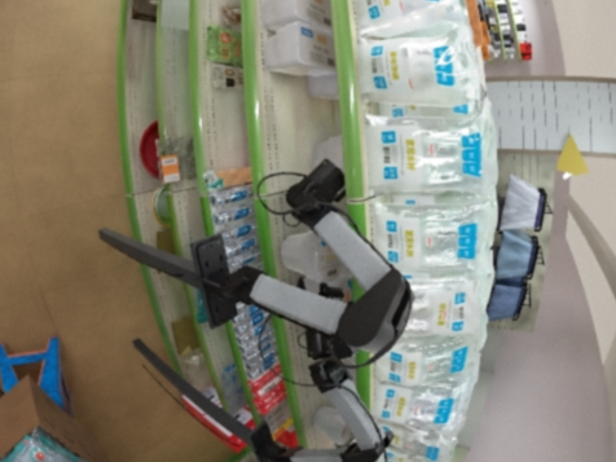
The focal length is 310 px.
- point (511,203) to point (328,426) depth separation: 93.1 cm.
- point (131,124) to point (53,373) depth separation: 35.1 cm.
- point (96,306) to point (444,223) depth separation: 68.9 cm.
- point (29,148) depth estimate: 92.5 cm.
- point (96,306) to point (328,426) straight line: 119.9 cm.
